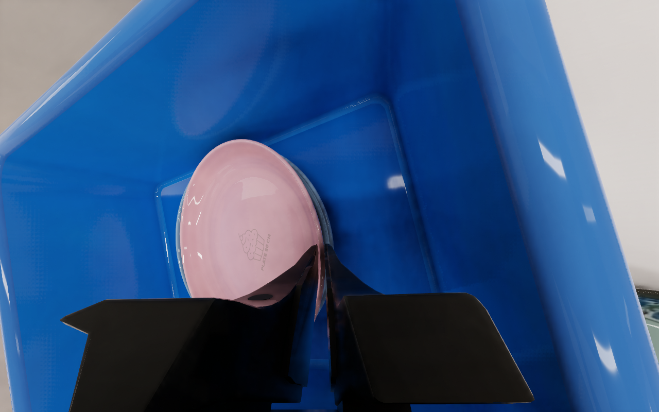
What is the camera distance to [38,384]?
0.178 metres

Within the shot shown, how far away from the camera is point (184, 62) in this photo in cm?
12.1

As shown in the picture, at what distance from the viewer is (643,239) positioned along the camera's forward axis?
131mm

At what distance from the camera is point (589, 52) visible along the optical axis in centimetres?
13.7

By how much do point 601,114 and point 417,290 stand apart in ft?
0.584

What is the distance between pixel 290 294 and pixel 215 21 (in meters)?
0.140

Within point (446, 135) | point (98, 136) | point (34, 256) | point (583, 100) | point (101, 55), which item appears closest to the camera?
point (446, 135)

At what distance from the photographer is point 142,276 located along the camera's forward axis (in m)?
0.253

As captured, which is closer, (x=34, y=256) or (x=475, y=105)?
(x=475, y=105)

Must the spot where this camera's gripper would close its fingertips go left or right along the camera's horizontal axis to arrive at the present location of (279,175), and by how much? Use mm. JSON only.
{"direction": "left", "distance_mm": 39}

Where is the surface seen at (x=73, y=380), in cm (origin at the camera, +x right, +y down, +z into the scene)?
(-24.8, 17.0, 19.3)

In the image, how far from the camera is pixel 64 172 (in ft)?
0.687

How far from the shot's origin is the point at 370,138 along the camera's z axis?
0.597ft

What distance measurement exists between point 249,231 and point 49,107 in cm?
16.0

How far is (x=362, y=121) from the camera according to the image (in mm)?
184

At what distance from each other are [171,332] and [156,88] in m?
0.174

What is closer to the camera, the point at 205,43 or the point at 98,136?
the point at 205,43

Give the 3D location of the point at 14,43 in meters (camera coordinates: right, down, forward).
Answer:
(-0.303, -0.156, 0.191)

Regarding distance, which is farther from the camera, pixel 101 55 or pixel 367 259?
pixel 367 259

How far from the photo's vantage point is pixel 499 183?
0.060 metres

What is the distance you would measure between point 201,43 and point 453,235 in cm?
17.5

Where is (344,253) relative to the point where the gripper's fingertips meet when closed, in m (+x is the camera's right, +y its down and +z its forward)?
(0.020, 0.023, 0.058)

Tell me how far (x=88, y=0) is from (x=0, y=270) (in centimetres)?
24.3

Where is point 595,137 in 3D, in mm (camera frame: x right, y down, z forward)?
(183, -47, 137)

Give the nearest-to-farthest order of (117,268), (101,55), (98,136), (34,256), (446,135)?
1. (446,135)
2. (101,55)
3. (98,136)
4. (34,256)
5. (117,268)

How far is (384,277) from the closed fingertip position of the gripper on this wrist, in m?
0.083

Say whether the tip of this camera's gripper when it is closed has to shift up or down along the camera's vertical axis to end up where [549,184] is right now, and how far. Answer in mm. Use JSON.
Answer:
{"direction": "up", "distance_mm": 28}
